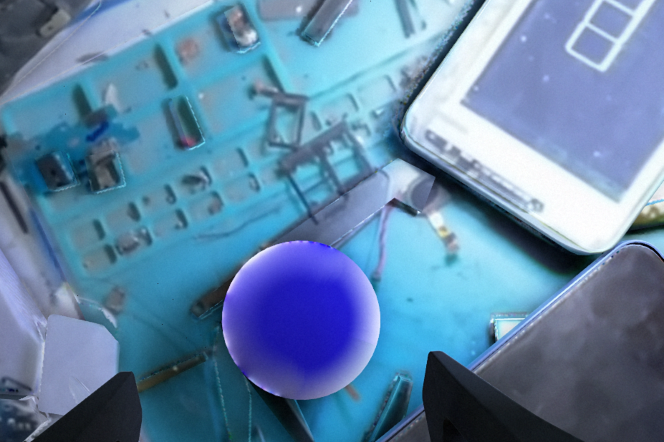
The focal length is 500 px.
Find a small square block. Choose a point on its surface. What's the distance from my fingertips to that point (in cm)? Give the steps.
Where the fingertips would meet: pixel (282, 381), depth: about 11.5 cm
Small square block: pixel (108, 177), depth: about 17.6 cm
Ahead = object depth - fingertip depth = 17.6 - 11.5 = 6.1 cm
Right of the fingertips: about -6.3 cm
Down from the fingertips: about -5.7 cm
Straight-line distance = sqrt(ahead^2 + right^2 + down^2) = sqrt(6.1^2 + (-6.3)^2 + (-5.7)^2) = 10.5 cm
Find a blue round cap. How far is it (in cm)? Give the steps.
Pixel: (299, 349)
Edges: (245, 264), (357, 376)
Apparent size = sqrt((357 - 245)^2 + (376 - 264)^2) = 158 px
True size: about 4.9 cm
Depth = focal length * true size / apparent size = 500 * 4.9 / 158 = 15.5 cm
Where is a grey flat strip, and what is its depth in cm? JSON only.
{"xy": [392, 182], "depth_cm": 17.1}
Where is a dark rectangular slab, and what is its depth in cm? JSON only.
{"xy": [540, 309], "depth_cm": 15.9}
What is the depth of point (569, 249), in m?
0.165
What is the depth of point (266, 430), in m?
0.176
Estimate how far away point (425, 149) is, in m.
0.163
